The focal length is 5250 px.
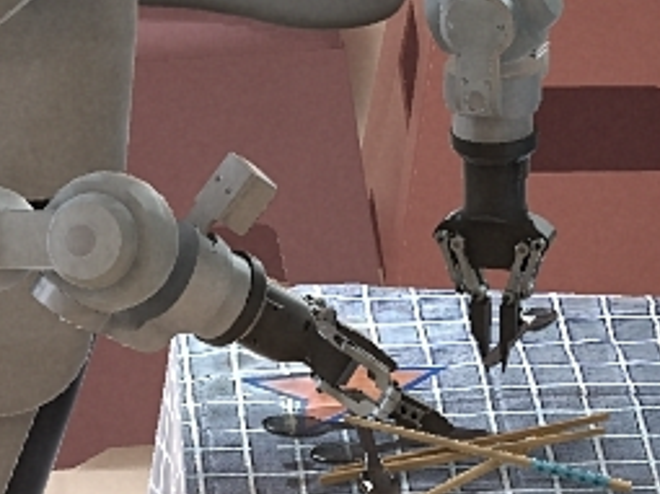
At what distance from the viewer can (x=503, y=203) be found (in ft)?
13.234

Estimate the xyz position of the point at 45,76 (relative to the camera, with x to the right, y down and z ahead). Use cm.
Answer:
(-20.8, -12.5, 384.8)

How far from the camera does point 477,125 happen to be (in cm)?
400.7

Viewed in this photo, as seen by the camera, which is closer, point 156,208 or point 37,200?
point 156,208

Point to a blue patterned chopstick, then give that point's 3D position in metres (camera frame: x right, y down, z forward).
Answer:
(565,472), at (0.186, 0.178, 4.158)

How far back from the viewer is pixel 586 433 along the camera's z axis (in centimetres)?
421.0

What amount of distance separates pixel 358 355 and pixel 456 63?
0.393 meters

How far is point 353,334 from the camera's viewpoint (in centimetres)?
375.6

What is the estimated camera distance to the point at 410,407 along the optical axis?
3.662m

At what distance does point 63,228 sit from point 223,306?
5.30 inches

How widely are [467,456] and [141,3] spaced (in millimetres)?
1202

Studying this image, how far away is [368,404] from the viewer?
3645mm

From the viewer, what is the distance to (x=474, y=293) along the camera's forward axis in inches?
160.37

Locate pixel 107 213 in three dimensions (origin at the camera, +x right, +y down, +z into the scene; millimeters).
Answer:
(-150, -23, 3535)

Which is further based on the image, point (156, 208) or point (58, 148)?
point (58, 148)

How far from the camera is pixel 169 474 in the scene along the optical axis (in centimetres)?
440.8

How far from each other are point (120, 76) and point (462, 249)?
1.117 feet

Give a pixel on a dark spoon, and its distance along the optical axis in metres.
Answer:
(376,484), 4.147 metres

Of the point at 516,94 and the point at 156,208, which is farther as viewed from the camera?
the point at 516,94
